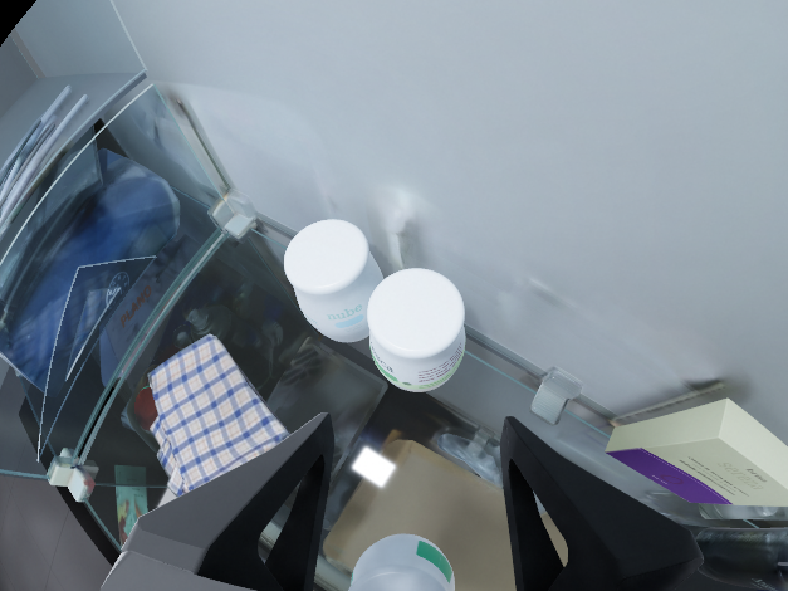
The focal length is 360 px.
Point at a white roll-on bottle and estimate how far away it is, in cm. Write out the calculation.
Pixel: (416, 303)
Edge pixels: (369, 328), (464, 328)
Apparent size = 464 - 369 = 95 px
Real size ~ 4.4 cm
Distance = focal length * real size / apparent size = 360 * 4.4 / 95 = 16.7 cm
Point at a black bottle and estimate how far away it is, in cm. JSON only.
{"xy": [762, 557], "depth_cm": 13.1}
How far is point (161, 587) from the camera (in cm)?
3.7
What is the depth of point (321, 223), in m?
0.182
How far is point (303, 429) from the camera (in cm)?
10.0
